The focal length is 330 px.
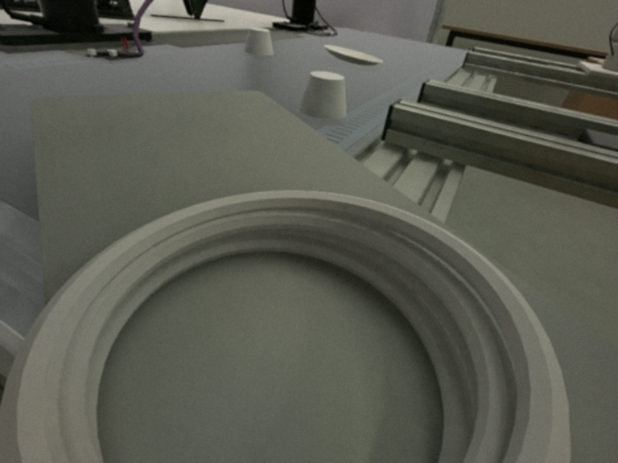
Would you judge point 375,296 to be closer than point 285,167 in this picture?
Yes

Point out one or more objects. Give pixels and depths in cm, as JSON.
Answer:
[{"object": "white cup", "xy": [261, 43], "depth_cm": 52.9}, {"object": "white plate", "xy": [359, 59], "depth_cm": 54.8}]

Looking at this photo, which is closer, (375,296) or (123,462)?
(123,462)

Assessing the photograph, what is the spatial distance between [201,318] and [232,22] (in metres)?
0.97

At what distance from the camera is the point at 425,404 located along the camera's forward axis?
0.297ft

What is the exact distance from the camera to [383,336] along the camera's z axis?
0.11m

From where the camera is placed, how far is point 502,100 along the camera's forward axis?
335mm

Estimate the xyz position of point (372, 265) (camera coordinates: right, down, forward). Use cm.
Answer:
(2.3, 1.2, 12.1)

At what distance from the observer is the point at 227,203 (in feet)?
0.37

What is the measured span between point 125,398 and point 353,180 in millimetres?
146

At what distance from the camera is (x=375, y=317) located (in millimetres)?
112

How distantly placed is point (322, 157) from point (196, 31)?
0.64 meters

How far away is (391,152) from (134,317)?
0.23 meters

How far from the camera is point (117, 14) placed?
65.4 cm

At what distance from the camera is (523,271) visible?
1419 millimetres

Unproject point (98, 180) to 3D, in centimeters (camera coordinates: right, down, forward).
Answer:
(-9.3, -2.3, 14.7)

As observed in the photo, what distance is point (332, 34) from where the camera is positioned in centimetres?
86.3
